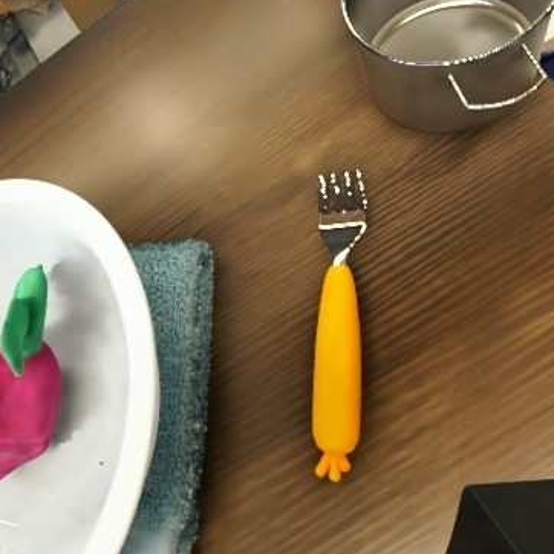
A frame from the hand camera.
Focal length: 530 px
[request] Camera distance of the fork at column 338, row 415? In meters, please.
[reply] ~0.245 m.
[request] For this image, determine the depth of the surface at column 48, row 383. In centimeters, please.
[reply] ~24.0 cm.
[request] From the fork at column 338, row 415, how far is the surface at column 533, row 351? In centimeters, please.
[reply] ~9.0 cm.
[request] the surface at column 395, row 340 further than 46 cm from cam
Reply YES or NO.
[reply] NO.
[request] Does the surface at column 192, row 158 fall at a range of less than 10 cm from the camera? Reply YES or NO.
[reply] NO.
